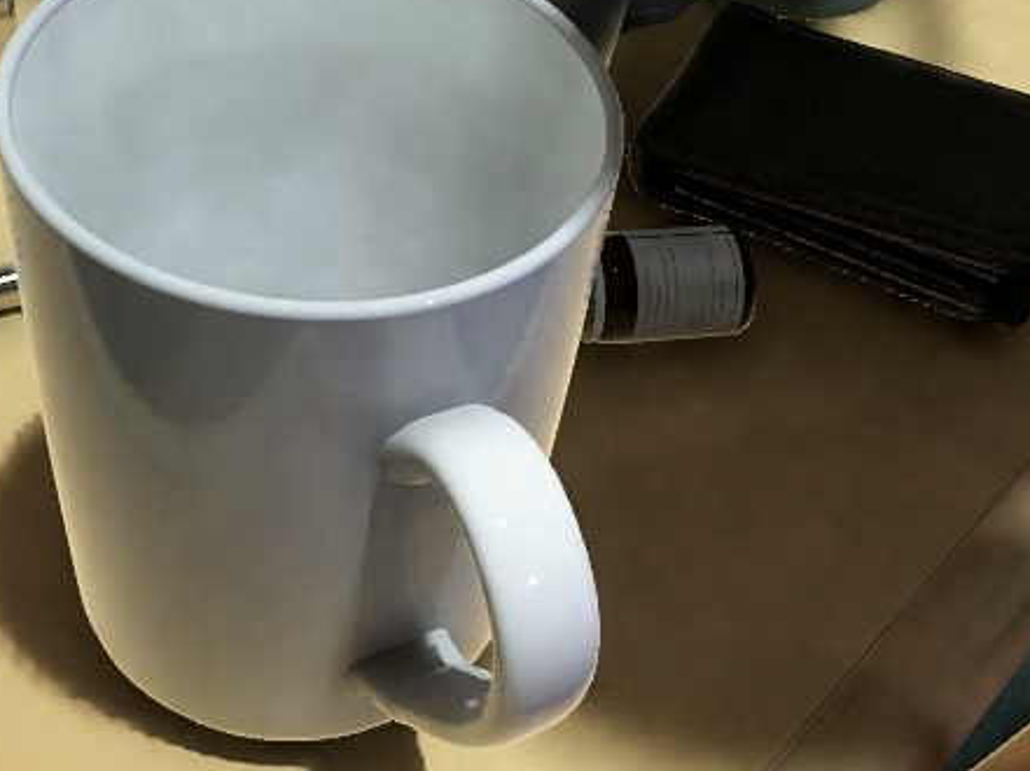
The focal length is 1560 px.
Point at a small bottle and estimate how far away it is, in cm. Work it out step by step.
Location: (690, 279)
Opposite edges: (605, 287), (756, 279)
Span in the image = sqrt((756 - 605)^2 + (287 - 279)^2) = 151 px
Actual span ≈ 3.6 cm
Depth = focal length * actual span / span in the image = 1560 * 3.6 / 151 = 37.2 cm
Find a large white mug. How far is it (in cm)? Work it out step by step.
Location: (337, 454)
Opposite edges: (23, 319), (579, 344)
Span in the image = sqrt((579 - 23)^2 + (344 - 319)^2) = 557 px
Actual span ≈ 7.8 cm
Depth = focal length * actual span / span in the image = 1560 * 7.8 / 557 = 21.8 cm
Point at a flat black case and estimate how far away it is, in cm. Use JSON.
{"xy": [1000, 146], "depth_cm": 40.3}
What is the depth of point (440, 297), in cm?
20.2
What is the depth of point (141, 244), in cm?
27.6
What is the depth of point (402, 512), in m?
0.23
